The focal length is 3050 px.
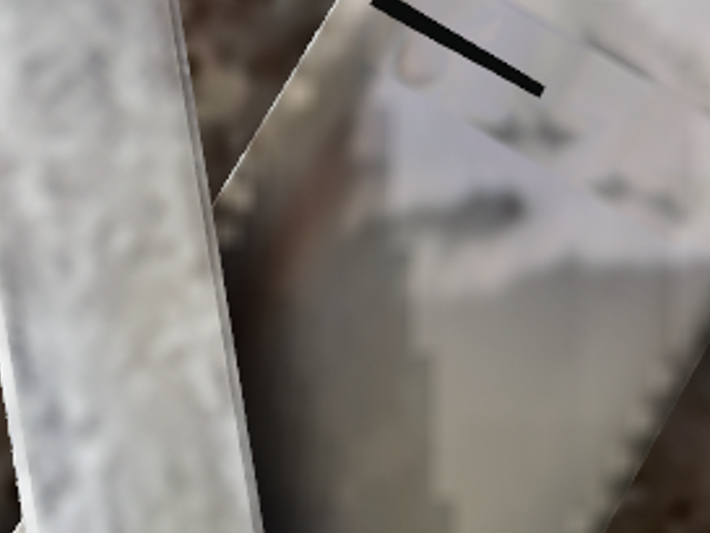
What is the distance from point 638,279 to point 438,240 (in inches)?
0.76

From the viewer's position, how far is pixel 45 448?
10.68 inches

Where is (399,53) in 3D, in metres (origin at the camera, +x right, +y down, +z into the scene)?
(0.004, -0.020, 0.289)

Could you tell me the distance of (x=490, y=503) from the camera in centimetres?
28.3

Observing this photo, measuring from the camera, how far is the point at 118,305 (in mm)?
274

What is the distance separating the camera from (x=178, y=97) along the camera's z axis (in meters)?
0.278

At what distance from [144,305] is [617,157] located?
4.8cm

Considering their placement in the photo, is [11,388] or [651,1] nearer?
[11,388]

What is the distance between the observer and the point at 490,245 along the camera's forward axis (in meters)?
0.287

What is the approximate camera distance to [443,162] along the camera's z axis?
288 mm

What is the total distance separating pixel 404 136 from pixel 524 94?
0.012 meters

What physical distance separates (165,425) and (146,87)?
3.1 centimetres

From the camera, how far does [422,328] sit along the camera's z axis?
285 millimetres

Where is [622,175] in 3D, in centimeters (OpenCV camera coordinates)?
(2.5, -0.9, 28.9)

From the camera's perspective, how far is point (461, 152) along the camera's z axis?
0.945ft

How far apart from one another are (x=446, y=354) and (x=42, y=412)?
0.039 metres

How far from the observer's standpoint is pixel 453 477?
28.3cm

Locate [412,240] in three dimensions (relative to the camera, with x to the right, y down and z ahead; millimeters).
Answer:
(5, -2, 286)
